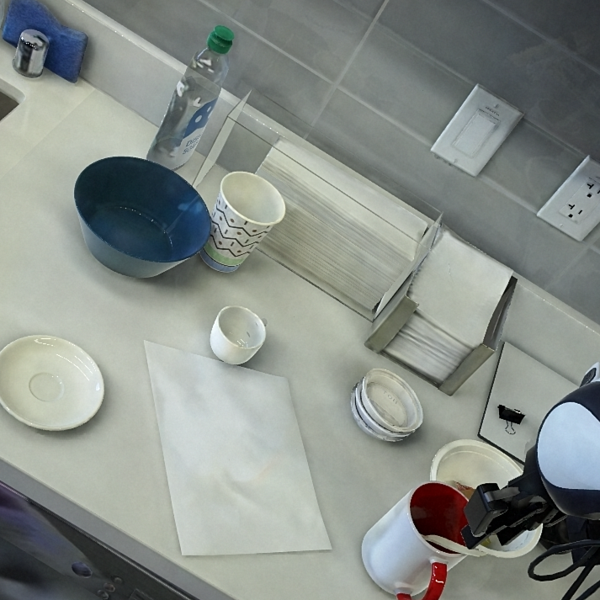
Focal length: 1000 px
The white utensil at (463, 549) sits one hundred five centimetres from the camera.
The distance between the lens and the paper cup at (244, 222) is one hundred twenty-three centimetres.
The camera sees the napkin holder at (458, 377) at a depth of one hundred thirty-two centimetres.
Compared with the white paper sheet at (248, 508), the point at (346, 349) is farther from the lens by twenty-two centimetres.
